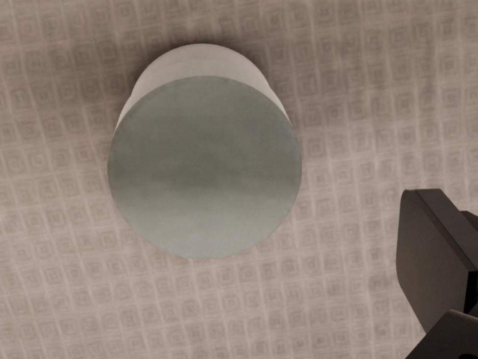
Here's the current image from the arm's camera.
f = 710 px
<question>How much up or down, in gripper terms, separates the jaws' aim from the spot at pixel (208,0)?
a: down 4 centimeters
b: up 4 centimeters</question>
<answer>b</answer>
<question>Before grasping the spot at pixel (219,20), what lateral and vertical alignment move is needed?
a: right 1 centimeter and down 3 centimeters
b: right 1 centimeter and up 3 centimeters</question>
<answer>b</answer>
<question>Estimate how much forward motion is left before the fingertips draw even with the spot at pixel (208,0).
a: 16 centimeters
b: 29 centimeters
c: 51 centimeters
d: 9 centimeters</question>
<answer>d</answer>
